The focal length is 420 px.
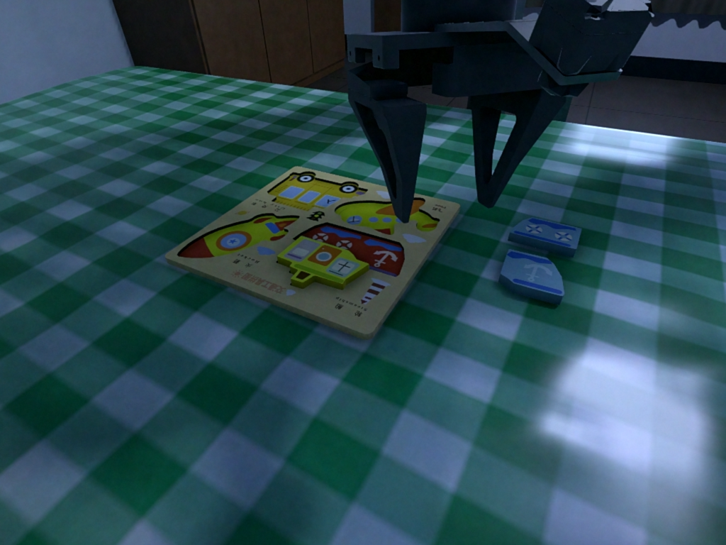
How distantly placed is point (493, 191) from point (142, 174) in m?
0.367

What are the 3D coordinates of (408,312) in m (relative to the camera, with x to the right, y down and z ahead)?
(0.030, 0.026, 0.277)

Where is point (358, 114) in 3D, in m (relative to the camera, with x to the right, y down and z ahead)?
(-0.003, -0.091, 0.244)

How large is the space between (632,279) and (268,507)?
0.276 m

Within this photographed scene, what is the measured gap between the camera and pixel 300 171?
431mm

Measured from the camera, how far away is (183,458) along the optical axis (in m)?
0.204

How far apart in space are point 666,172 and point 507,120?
19.7cm

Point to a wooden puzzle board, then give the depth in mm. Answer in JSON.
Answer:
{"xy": [371, 223], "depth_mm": 357}

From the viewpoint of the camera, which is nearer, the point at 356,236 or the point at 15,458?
the point at 15,458

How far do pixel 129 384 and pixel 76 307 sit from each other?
0.090 metres

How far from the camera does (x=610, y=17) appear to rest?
128mm

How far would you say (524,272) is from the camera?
0.295m

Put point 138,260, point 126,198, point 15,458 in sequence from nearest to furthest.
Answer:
1. point 15,458
2. point 138,260
3. point 126,198

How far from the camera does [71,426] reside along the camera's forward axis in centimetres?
21.7

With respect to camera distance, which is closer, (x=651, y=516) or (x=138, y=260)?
(x=651, y=516)

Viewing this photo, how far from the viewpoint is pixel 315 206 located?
375 mm

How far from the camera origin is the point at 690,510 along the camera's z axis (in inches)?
7.18

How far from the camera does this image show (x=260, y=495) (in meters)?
0.190
